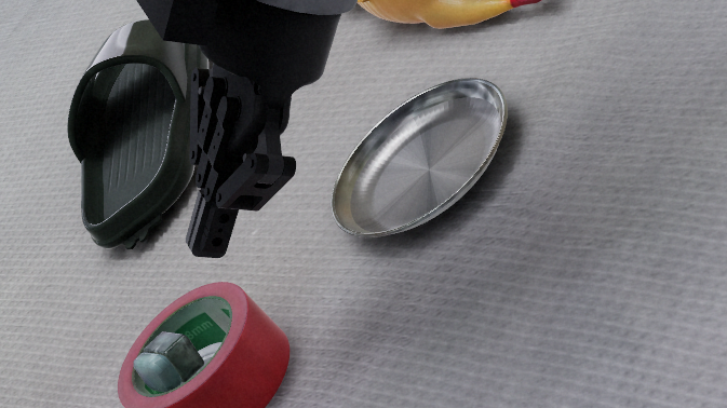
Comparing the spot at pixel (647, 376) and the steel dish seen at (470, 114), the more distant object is the steel dish seen at (470, 114).
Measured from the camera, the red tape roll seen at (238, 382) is 116.1 centimetres away.
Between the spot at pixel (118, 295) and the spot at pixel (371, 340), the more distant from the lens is the spot at pixel (118, 295).
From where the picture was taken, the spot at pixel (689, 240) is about 103.9 centimetres away.
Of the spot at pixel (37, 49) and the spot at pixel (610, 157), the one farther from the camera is the spot at pixel (37, 49).
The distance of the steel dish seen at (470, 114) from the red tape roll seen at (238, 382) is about 24.3 centimetres.
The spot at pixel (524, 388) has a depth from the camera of 103.9 centimetres.
